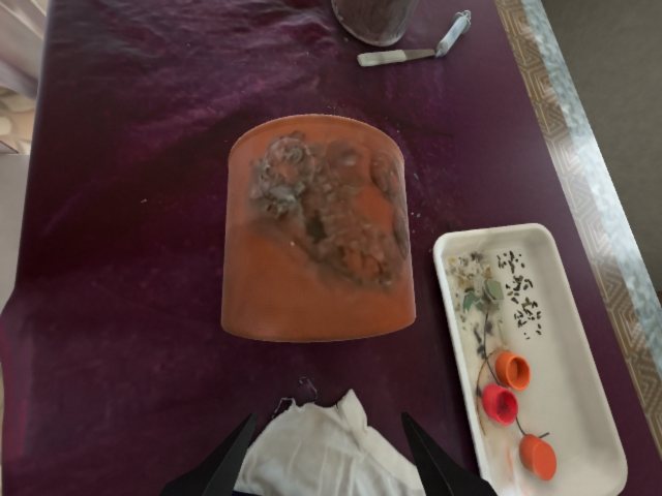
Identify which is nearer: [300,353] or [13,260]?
[300,353]

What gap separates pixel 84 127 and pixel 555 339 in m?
0.536

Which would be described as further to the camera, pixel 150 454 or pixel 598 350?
pixel 598 350

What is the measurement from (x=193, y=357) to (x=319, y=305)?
0.148 m

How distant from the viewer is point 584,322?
26.5cm

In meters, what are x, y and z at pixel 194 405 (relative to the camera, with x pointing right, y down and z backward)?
(-0.104, 0.121, -0.150)

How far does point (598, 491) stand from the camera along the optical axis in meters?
0.197

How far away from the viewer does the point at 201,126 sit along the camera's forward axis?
0.624 feet

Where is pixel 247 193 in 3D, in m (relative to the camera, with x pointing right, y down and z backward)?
(-0.038, -0.025, -0.089)

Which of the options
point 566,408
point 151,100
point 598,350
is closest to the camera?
point 151,100

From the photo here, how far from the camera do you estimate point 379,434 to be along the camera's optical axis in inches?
6.86

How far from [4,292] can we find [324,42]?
76.8 centimetres

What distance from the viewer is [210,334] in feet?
0.528

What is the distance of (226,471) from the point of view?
0.063 m

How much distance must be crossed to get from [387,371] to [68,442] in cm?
23.7

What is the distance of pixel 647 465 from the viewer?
24.5 cm

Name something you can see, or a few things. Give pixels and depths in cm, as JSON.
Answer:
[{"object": "orange cap", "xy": [545, 460], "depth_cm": 19.4}, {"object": "white tray", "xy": [572, 397], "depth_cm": 23.0}, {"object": "orange clay pot", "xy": [347, 258], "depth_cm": 7.8}]

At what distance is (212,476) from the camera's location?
5.6 cm
